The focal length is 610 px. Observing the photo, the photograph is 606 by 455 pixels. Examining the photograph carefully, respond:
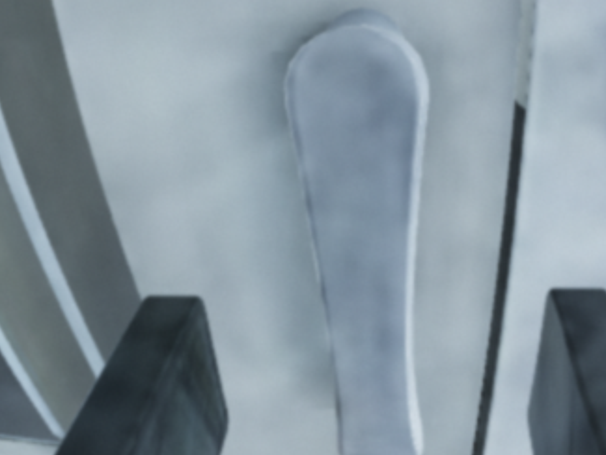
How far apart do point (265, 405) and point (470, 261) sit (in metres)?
0.070

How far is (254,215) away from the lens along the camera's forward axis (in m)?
0.120

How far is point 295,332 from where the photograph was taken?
138 millimetres

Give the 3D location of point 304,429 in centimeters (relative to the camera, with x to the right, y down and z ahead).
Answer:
(0.0, 5.5, 16.1)

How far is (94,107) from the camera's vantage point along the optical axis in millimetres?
110

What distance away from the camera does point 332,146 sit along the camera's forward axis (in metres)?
0.080

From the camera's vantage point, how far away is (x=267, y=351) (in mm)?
143

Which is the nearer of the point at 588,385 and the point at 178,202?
the point at 588,385

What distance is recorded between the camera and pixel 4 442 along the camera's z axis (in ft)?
0.663

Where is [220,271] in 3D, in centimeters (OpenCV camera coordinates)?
(-1.8, 0.9, 13.0)

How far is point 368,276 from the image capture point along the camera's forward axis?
0.289ft

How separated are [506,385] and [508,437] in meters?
0.024

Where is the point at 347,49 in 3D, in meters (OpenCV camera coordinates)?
(0.005, -0.023, 0.075)

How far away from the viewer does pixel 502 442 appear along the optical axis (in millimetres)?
154

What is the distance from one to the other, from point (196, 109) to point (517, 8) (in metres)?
0.058

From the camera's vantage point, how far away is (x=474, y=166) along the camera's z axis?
10.8 cm

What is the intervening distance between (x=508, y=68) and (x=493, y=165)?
19mm

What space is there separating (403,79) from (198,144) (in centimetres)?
4.9

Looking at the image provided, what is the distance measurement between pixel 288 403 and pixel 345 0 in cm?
10.3
